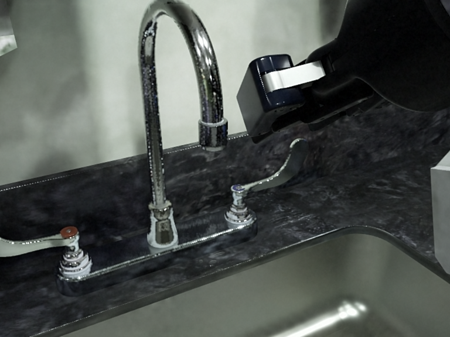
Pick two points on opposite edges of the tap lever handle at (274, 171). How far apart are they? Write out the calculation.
True span ≈ 12.1 cm
Edges: (233, 202), (308, 147)
Span in pixels = sqrt((308 - 233)^2 + (202 - 147)^2) = 93 px
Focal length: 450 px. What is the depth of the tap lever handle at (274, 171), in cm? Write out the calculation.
Distance = focal length * true span / span in pixels = 450 * 12.1 / 93 = 58.5 cm
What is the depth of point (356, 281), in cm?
63.1
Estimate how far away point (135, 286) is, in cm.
49.7
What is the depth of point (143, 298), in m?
0.484
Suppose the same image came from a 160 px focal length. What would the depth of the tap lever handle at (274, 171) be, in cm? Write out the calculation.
Distance = focal length * true span / span in pixels = 160 * 12.1 / 93 = 20.8 cm
